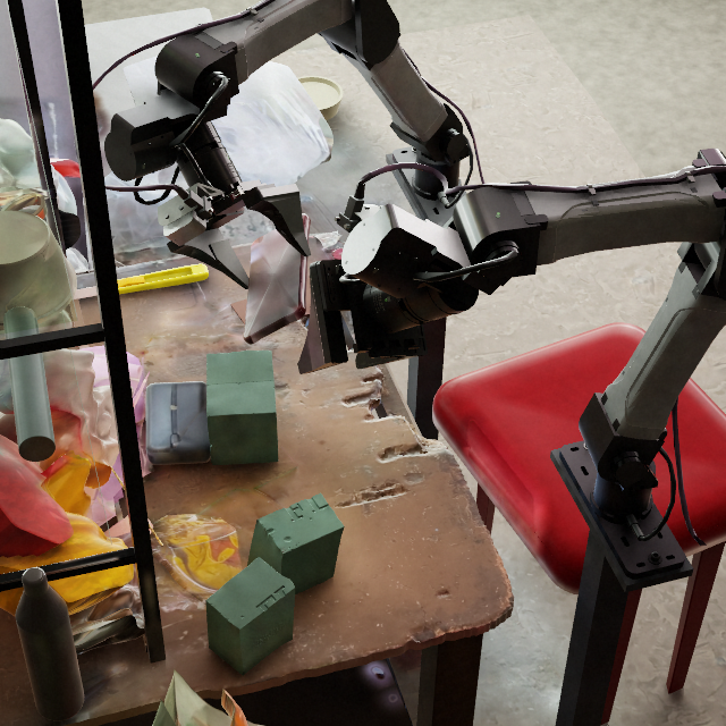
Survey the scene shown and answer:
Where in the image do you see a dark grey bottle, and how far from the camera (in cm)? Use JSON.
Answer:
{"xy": [58, 699], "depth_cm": 145.8}

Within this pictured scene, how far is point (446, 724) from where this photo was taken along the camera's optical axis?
179.3 centimetres

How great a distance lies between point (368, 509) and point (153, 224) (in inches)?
43.68

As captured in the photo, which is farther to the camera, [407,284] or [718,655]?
[718,655]

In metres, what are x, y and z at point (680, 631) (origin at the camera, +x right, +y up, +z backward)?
(0.479, -0.405, -2.280)

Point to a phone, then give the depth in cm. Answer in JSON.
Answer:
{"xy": [272, 297], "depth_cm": 170.7}

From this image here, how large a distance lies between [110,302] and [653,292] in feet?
6.622

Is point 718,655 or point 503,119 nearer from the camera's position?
point 718,655

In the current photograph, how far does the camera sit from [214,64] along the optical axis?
1633 mm

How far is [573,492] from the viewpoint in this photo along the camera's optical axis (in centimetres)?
172.5

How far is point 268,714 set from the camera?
202.6 centimetres

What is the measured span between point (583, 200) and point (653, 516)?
457 mm

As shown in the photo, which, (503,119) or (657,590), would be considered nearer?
(657,590)

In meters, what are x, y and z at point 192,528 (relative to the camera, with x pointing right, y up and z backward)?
(-0.189, -0.182, -1.669)

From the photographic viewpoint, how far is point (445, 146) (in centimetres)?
201.6

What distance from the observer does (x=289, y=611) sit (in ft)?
5.031

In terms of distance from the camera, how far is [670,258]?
313.8cm

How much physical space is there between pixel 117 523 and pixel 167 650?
17.5cm

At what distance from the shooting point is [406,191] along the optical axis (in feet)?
7.004
